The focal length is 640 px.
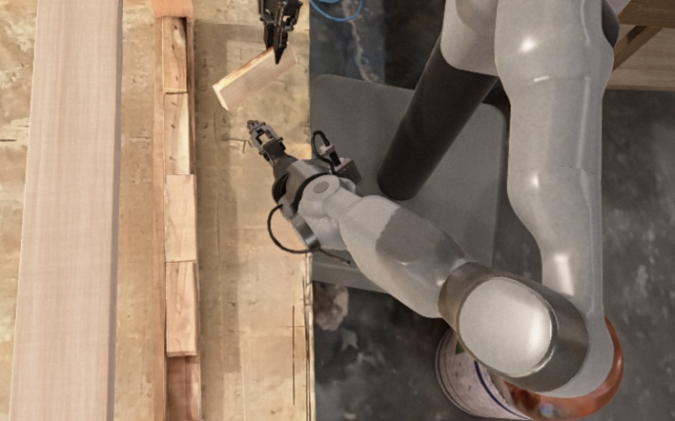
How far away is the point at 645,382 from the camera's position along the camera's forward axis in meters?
1.932

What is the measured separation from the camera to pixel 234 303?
111.6 cm

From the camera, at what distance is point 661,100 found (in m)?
2.237

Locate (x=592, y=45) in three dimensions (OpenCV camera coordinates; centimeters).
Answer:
(24.7, -16.0, 62.7)

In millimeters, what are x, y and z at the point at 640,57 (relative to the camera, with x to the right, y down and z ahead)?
(936, -472, 2003)

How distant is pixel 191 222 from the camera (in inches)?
43.38

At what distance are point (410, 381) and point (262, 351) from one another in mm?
875

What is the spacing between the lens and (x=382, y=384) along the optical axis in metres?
1.849

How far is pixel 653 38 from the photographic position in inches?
79.77

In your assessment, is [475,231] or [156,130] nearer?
[156,130]

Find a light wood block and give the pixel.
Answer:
(238, 84)

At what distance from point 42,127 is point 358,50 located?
1.751 metres

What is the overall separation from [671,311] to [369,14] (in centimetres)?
138.2

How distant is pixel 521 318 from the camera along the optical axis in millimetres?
547

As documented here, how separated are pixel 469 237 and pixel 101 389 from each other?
1.380m

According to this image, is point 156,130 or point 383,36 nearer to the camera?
point 156,130

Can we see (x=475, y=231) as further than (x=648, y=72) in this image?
No

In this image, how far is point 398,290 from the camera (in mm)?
725
